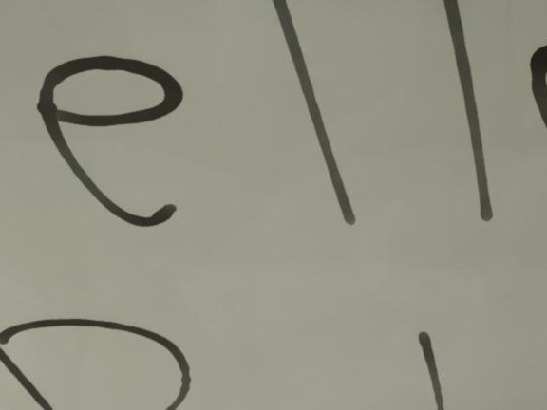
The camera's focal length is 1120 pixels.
Operator: Identify the one closer to the camera: point (319,360) or point (526,40).
Robot: Point (526,40)
Operator: how far point (319,360) from point (348,12)
Robot: 4.3 in
Operator: Which one is more in the foreground, point (348,12) or point (79,219)?
Robot: Point (348,12)
Operator: What is the distance between the camera and point (213,302)?
Robot: 9.8 in
